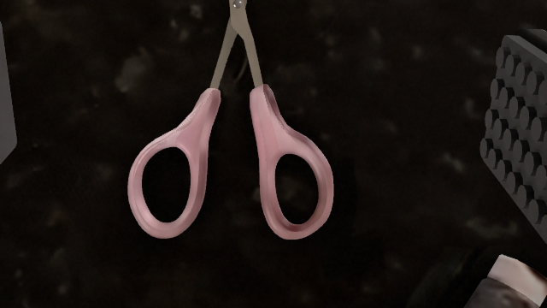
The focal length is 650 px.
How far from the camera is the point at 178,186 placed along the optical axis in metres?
0.18

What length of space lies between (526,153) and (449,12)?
0.368 feet

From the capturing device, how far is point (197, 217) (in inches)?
7.07

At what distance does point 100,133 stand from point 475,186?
0.11 metres

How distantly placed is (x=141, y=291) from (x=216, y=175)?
3.7cm

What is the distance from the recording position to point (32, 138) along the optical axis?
18.0 cm

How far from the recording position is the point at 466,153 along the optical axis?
18.5cm

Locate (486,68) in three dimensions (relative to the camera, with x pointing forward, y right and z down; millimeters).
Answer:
(188, 62, -25)

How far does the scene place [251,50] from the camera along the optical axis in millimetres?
181

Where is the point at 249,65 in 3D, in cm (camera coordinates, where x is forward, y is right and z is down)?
(18.0, -0.7, -2.5)

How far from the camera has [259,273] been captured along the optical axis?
178mm

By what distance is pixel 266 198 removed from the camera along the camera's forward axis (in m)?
0.18

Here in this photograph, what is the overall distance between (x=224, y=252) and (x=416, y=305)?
0.06 m

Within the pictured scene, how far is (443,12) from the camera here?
7.45 inches

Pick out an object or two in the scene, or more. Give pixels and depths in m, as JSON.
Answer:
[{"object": "pink scissors", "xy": [273, 136], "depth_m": 0.177}]
